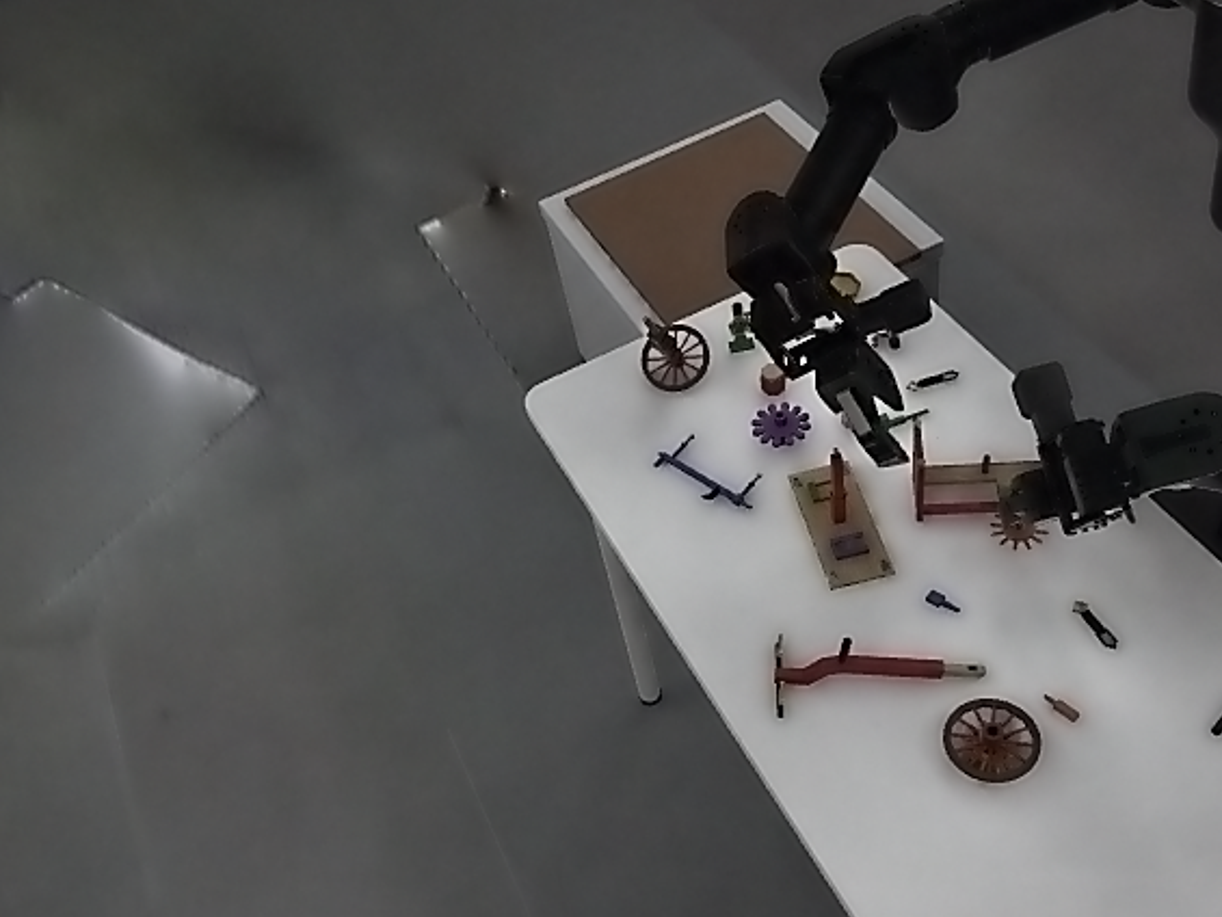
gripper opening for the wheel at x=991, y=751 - 0.10 m.
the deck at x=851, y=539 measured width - 0.08 m.
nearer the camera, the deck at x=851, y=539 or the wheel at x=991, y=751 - The wheel.
